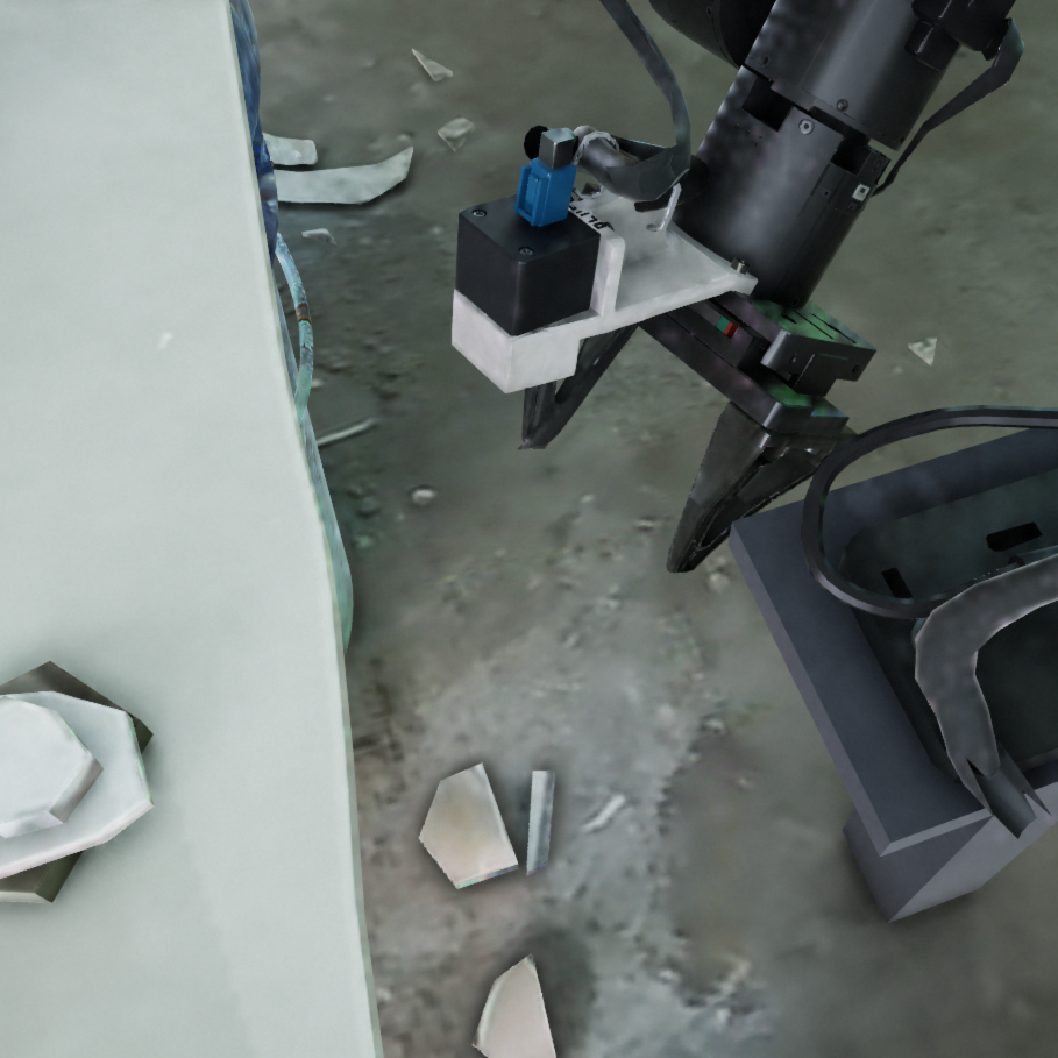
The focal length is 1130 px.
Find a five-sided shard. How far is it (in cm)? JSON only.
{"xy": [461, 811], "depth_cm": 58.5}
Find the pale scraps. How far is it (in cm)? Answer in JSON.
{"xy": [345, 185], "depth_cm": 81.6}
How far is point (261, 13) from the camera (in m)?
0.924
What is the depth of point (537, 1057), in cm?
52.7
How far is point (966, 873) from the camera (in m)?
0.505
